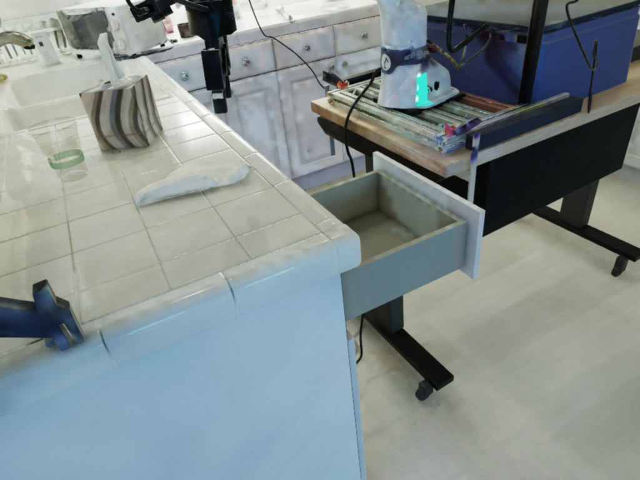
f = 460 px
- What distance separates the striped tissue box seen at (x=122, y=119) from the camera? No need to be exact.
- It's about 1.00 m away.
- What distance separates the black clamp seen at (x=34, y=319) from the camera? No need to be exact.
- It's about 0.49 m away.
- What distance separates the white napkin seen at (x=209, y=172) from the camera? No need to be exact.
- It's about 0.88 m away.
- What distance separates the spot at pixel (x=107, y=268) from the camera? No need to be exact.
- It's about 0.65 m away.
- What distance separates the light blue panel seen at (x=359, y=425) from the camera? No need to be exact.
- It's about 0.91 m away.
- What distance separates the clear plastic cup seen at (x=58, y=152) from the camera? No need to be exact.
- It's about 0.87 m away.
